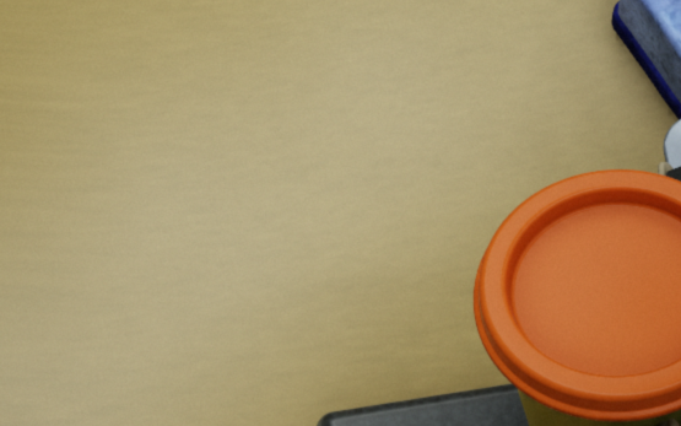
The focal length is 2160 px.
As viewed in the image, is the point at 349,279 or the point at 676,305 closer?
the point at 676,305

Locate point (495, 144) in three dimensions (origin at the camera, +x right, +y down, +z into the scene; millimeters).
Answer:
(38, -17, 526)

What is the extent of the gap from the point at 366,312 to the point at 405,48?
80 mm

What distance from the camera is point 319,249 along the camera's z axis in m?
0.51

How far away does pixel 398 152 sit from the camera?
1.723ft

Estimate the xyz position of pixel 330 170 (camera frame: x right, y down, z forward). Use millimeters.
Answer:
(-2, -10, 522)

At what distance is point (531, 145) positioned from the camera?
0.53 metres

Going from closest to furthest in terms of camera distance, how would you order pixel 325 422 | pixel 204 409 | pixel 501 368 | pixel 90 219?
pixel 501 368
pixel 325 422
pixel 204 409
pixel 90 219

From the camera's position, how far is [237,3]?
21.83 inches

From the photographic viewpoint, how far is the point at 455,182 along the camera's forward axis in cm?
52.0

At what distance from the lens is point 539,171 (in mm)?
521

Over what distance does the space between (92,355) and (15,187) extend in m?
0.05

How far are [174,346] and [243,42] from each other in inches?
3.63

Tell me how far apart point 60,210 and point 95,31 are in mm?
57

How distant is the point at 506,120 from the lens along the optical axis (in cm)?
53.1

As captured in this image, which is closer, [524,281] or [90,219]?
[524,281]

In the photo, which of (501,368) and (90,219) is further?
(90,219)

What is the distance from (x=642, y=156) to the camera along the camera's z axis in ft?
1.72

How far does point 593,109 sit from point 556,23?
0.03m

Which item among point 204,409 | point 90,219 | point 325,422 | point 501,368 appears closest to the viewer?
point 501,368

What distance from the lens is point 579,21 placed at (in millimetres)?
549

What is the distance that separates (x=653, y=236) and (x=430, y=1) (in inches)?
6.86

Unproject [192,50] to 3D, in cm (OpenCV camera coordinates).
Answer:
(-3.8, -4.1, 54.5)
